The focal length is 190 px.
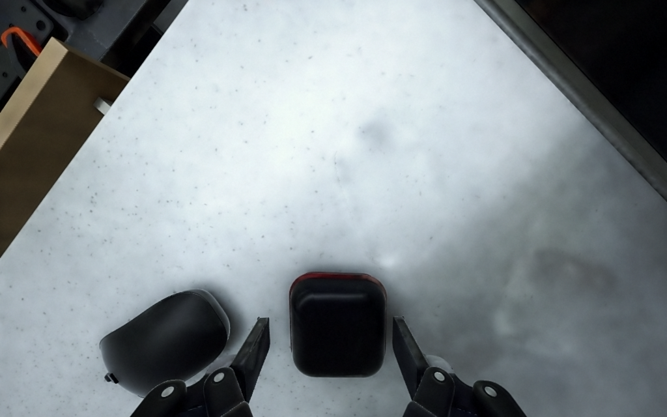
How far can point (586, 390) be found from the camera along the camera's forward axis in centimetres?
16.5

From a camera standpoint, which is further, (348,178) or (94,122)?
(94,122)

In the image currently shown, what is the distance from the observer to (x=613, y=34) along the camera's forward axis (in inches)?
5.15

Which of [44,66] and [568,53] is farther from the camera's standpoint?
[44,66]

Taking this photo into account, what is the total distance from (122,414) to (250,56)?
1.068 ft

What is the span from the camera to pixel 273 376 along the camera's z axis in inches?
6.63

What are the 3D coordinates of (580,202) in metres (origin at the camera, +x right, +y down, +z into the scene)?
(0.190, -0.005, 0.149)

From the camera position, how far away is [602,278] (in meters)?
0.15

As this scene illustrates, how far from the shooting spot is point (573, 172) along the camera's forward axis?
147mm

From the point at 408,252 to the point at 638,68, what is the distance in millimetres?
200

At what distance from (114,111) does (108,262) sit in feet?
0.40

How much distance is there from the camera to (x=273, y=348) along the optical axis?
166mm

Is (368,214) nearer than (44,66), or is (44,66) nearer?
(368,214)

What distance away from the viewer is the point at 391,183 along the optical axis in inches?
5.90

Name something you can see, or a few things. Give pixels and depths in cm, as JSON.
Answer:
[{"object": "black computer mouse", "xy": [169, 337], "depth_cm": 13.5}]

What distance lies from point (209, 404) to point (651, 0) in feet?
1.12

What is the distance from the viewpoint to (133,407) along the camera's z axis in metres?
0.17

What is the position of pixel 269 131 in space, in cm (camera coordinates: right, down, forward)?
(-4.9, -5.8, 14.7)
